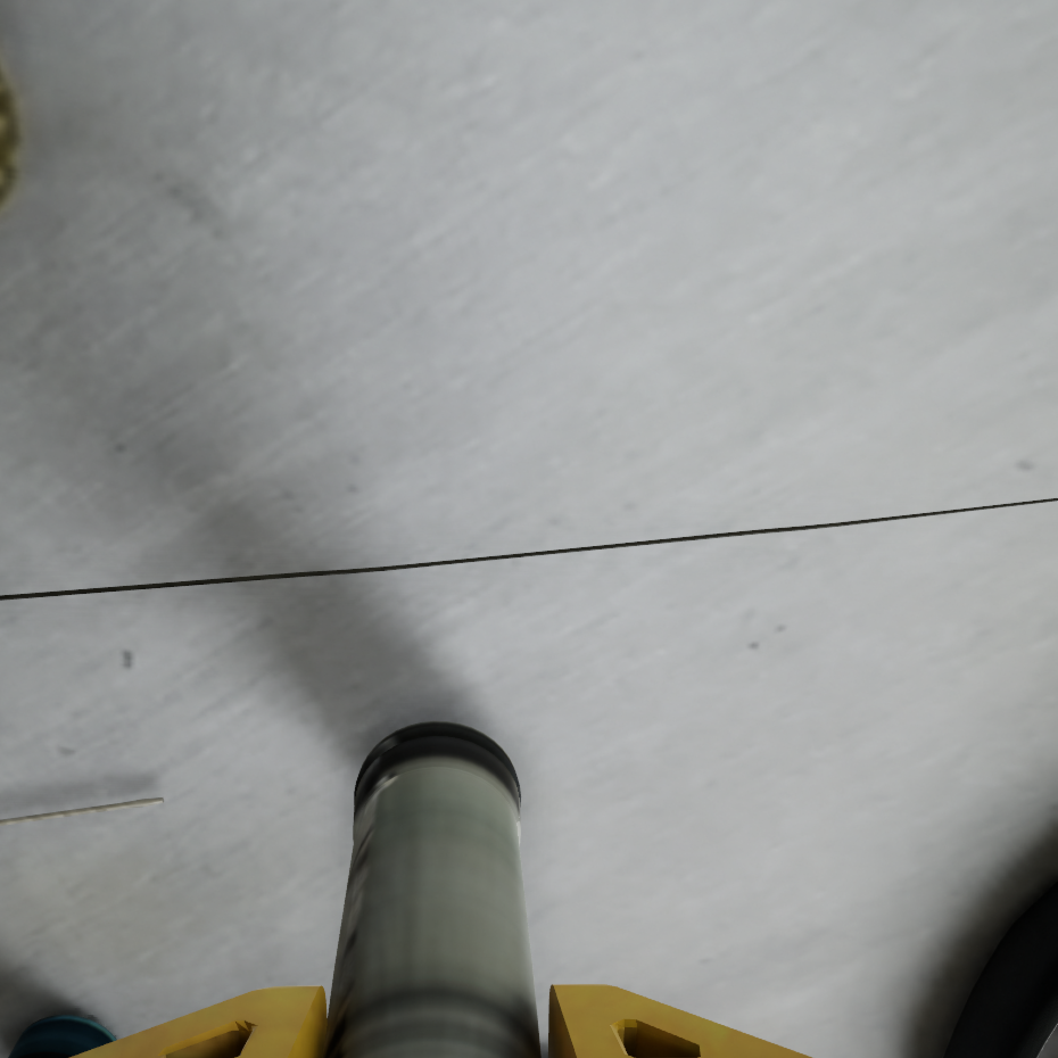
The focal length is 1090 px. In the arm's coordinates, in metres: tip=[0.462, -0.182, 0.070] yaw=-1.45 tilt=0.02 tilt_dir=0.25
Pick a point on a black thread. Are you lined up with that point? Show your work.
Black thread: pixel (364, 569)
Where the gripper would land: (441, 748)
Gap right in the image ≈ -0.005 m
Gap up in the image ≈ 0.036 m
Image right, in the arm's axes = (cos(yaw), sin(yaw)) = (cos(-1.45), sin(-1.45)) = (0.121, -0.993)
Image up, in the arm's axes = (-sin(yaw), cos(yaw)) = (0.993, 0.121)
Move = gap right × image right + gap up × image up = -0.005 × (0.121, -0.993) + 0.036 × (0.993, 0.121) = (0.035, 0.009) m
Target = tip + move = (0.462, -0.182) + (0.035, 0.009) = (0.497, -0.173) m
Distance to move = √(0.035² + 0.009²) = 0.036 m
Lined up (within 0.02 m)? 0.036 ≥ 0.02, so no
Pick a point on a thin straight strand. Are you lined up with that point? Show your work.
Thin straight strand: pixel (67, 813)
Where the gripper would land: (441, 748)
Gap right in the image ≈ -0.045 m
Gap up in the image ≈ -0.008 m
Image right, in the arm's axes = (cos(yaw), sin(yaw)) = (cos(-1.45), sin(-1.45)) = (0.121, -0.993)
Image up, in the arm's axes = (-sin(yaw), cos(yaw)) = (0.993, 0.121)
Move = gap right × image right + gap up × image up = -0.045 × (0.121, -0.993) + (-0.008) × (0.993, 0.121) = (-0.013, 0.044) m
Target = tip + move = (0.462, -0.182) + (-0.013, 0.044) = (0.449, -0.138) m
Distance to move = √((-0.013)² + 0.044²) = 0.046 m
Lined up (within 0.02 m)? 0.046 ≥ 0.02, so no
